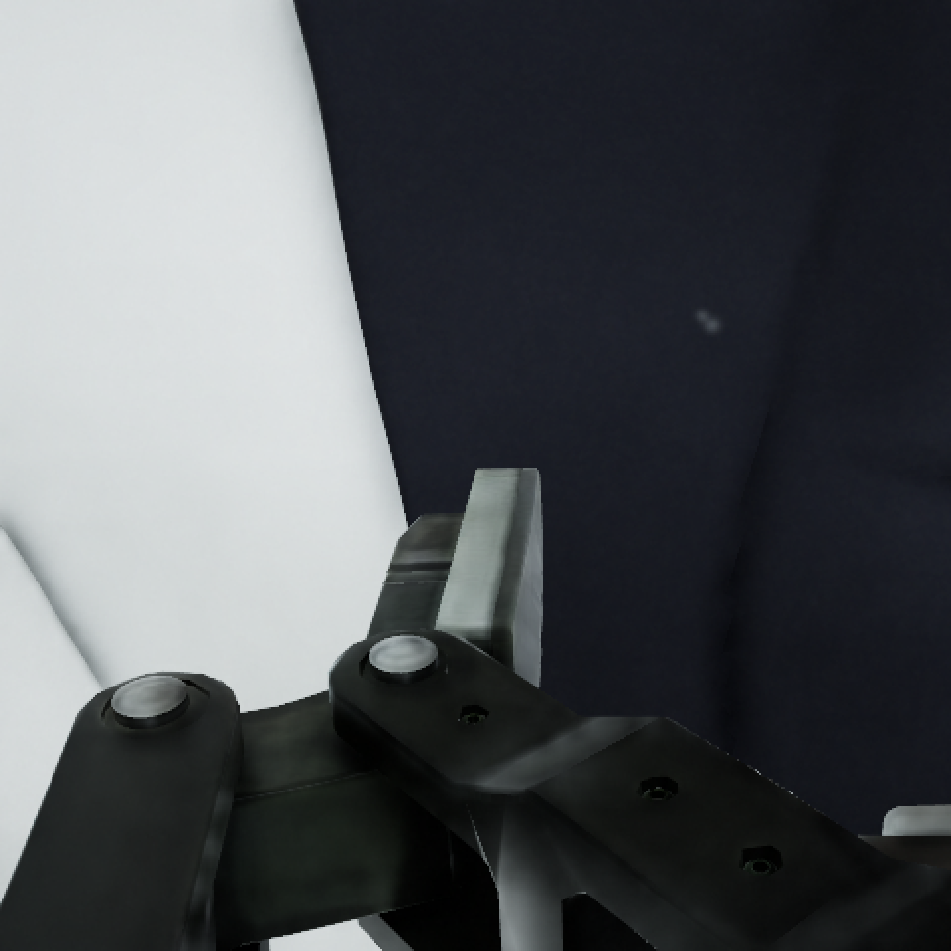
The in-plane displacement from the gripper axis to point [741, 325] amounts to 0.008 m left and 0.033 m down.
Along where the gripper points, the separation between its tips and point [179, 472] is 0.150 m.
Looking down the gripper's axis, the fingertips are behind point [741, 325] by 0.158 m.
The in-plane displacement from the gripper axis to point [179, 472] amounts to 0.138 m left and 0.066 m down.
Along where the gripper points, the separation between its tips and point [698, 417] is 0.142 m.
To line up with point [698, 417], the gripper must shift left.
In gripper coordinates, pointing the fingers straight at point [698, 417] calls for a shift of 0.018 m left and 0.048 m down.
